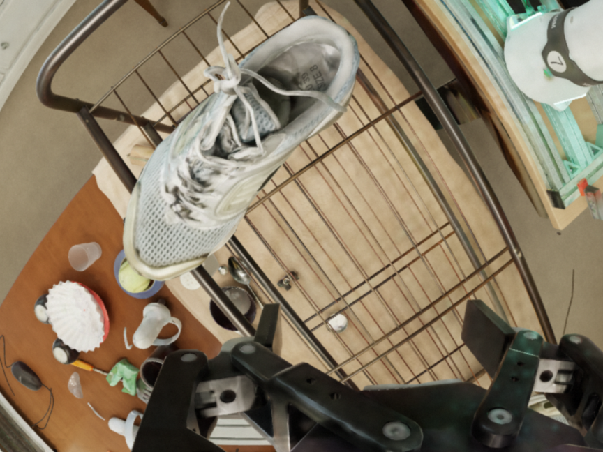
Prompt: In order to align with point (167, 153), should the arm translate left or right? Use a full sentence.
Response: Relative to the gripper, point (167, 153) is on the left.

Prompt: How should I move — left/right, up/down — so the gripper aims at the shoe rack located at (389, 118)? Use a full sentence.
Response: To line the gripper up with the shoe rack located at (389, 118), it should move 8.5 centimetres right and 13.1 centimetres up.

Prompt: How far past the fingertips, in the pointing direction, is the shoe rack located at (389, 118)? Use a full sentence.
Response: The approach depth from the fingertips to the shoe rack located at (389, 118) is about 34.8 centimetres.

Prompt: Vertical offset of point (104, 12) w.r.t. gripper axis, end-effector frame. Use a full sentence.
Response: In the gripper frame, the vertical correction needed to align with point (104, 12) is 19.6 centimetres up.

Prompt: What depth does the camera see point (104, 12) at? Use a full sentence.
Response: The camera sees point (104, 12) at a depth of 18.4 centimetres.

Prompt: To point the jaws dead-on at point (302, 92), how much should they move horizontally and vertically in the gripper frame? Use a full sentence.
Response: For the TCP to aim directly at point (302, 92), the required in-plane correction is 3.4 centimetres left and 11.5 centimetres up.

Prompt: How far should the hand move laterally to line up with point (104, 12)? Use a full sentence.
Response: With respect to the gripper tips, the lateral displacement of point (104, 12) is 18.2 centimetres left.

